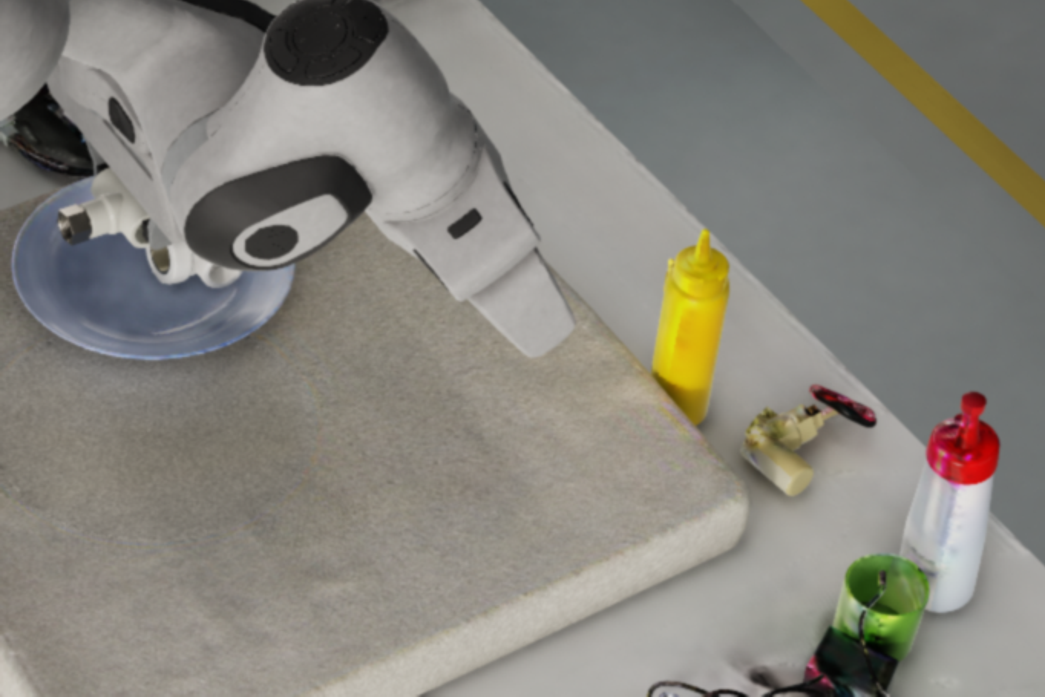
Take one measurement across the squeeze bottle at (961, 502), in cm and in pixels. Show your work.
True size ≈ 5.1 cm
Edges: (914, 493), (989, 508)
Size in pixels = √((989 − 914)² + (508 − 493)²) = 76 px
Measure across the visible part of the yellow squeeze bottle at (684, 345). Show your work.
True size ≈ 4.6 cm
Edges: (656, 340), (718, 352)
Size in pixels = √((718 − 656)² + (352 − 340)²) = 63 px
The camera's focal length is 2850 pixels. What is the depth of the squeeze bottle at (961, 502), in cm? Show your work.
Distance from the camera = focal length × true size / size in pixels = 2850 × 5.1 / 76 = 191.2 cm
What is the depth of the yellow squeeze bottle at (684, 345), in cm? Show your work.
Distance from the camera = focal length × true size / size in pixels = 2850 × 4.6 / 63 = 208.1 cm
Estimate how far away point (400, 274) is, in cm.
211.1
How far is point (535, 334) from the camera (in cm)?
174.7
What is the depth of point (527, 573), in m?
1.916
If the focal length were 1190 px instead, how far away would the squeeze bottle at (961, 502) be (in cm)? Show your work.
Distance from the camera = focal length × true size / size in pixels = 1190 × 5.1 / 76 = 79.9 cm
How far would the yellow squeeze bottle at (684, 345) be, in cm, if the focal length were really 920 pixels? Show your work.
Distance from the camera = focal length × true size / size in pixels = 920 × 4.6 / 63 = 67.2 cm
